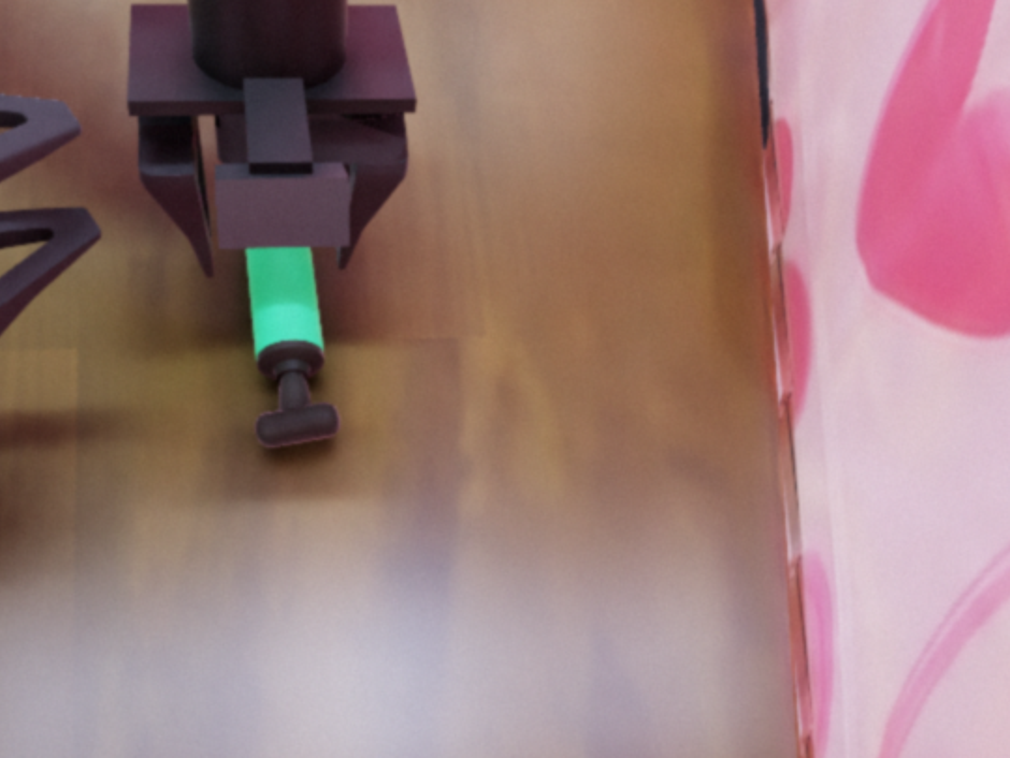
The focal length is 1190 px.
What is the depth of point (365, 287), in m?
0.557
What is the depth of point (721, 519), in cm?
53.2
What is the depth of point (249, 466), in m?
0.515
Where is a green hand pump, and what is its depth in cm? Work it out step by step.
Position in the image: (275, 350)
Opposite edges: (254, 348), (323, 344)
Size in the image = √((323 - 254)² + (348 - 344)²) = 69 px
Physical size ≈ 2.9 cm
Distance from the camera = focal length · physical size / size in the image = 1190 · 2.9 / 69 = 50.0 cm
